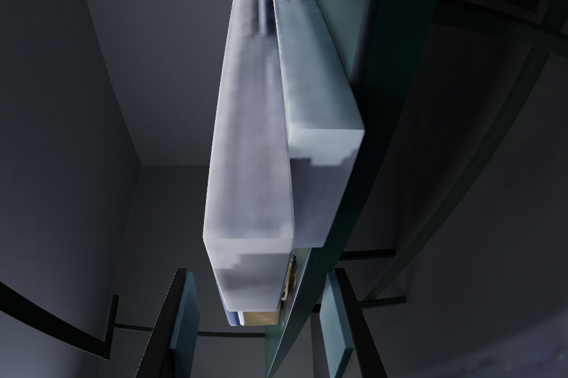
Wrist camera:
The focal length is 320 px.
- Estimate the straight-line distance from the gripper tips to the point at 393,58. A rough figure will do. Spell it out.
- Twelve centimetres.
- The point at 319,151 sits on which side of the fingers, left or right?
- Right.
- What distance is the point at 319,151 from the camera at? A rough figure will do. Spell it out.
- Thirteen centimetres.
